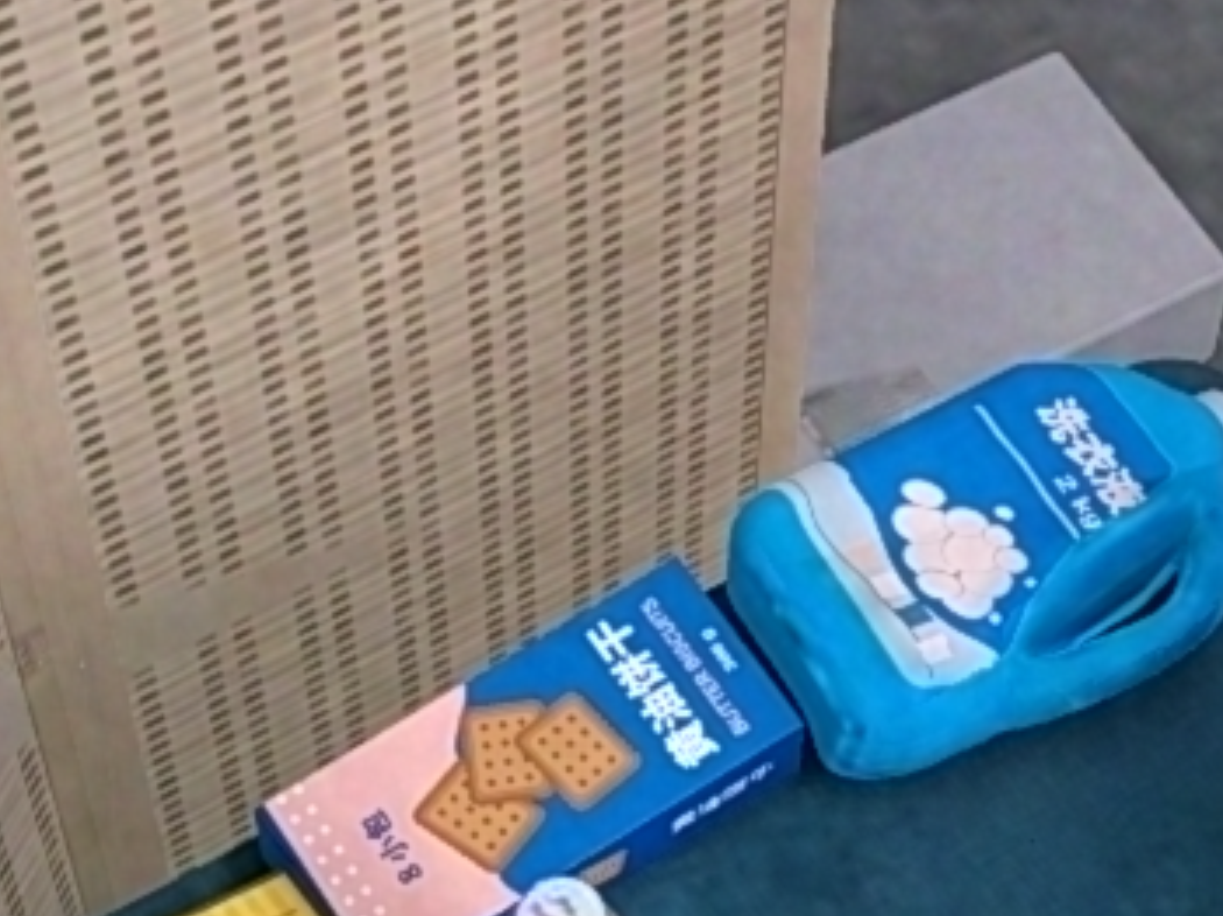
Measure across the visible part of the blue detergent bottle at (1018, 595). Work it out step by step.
Physical size ~ 14.8 cm
Edges: (925, 409), (1075, 709)
Apparent size = sqrt((1075 - 925)**2 + (709 - 409)**2) = 335 px
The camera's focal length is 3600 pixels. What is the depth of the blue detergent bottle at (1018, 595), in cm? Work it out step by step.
Distance = focal length * physical size / apparent size = 3600 * 14.8 / 335 = 159.0 cm
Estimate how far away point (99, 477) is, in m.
1.819
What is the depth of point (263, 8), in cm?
161.9
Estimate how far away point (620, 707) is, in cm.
152.2
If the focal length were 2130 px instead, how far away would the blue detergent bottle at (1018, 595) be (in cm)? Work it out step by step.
Distance = focal length * physical size / apparent size = 2130 * 14.8 / 335 = 94.1 cm
